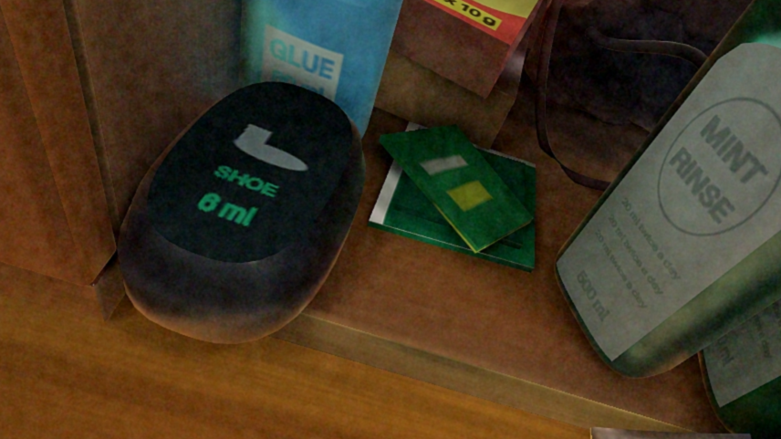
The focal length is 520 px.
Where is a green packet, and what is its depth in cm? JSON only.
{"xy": [466, 219], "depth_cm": 24.8}
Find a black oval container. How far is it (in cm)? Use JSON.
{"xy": [214, 277], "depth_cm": 16.4}
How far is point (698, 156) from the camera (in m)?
0.180
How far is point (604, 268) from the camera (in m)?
0.224
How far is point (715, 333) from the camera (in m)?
0.204
